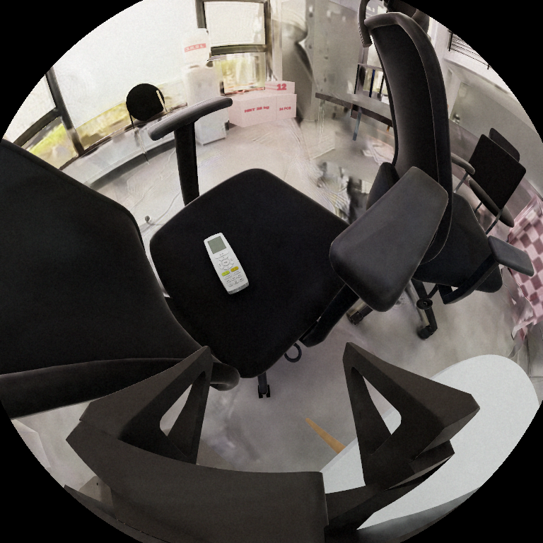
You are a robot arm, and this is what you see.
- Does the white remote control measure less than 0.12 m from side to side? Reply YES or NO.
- YES
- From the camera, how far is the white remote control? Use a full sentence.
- Seen from the camera, the white remote control lies at a depth of 0.40 m.
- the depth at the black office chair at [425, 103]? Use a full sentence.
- The distance between the camera and the black office chair at [425, 103] comes out to 0.20 m.
